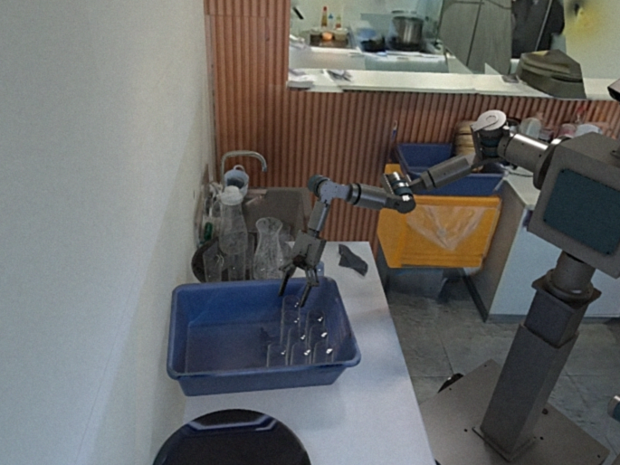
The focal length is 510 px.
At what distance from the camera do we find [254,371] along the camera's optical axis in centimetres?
131.3

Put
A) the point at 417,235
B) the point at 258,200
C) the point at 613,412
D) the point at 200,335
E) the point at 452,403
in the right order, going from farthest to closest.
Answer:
the point at 417,235, the point at 258,200, the point at 452,403, the point at 200,335, the point at 613,412

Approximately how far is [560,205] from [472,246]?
1443 millimetres

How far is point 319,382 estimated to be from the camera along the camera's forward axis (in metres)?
1.430

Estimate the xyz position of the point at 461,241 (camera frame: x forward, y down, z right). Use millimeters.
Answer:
(2784, 47, 823)

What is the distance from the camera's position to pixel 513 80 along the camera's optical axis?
2786 mm

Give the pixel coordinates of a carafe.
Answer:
[229, 222]

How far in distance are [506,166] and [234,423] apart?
2.111 meters

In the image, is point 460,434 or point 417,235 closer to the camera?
point 460,434

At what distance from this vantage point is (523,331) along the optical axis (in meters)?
1.645

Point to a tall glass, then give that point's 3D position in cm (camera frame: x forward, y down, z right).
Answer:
[238,265], at (176.0, 11.4, -24.6)

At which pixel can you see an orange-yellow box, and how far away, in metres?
(444, 232), 2.742 metres

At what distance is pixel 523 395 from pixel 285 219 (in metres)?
1.369

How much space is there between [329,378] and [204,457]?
1.264 ft

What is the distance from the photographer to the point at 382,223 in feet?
9.819

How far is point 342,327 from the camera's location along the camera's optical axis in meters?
1.493

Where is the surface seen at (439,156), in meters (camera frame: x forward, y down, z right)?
(2.855, -0.427, 0.722)

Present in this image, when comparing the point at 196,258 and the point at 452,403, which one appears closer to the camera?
the point at 196,258

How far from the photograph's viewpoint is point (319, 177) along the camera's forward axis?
4.995ft

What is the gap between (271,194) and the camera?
2.535m
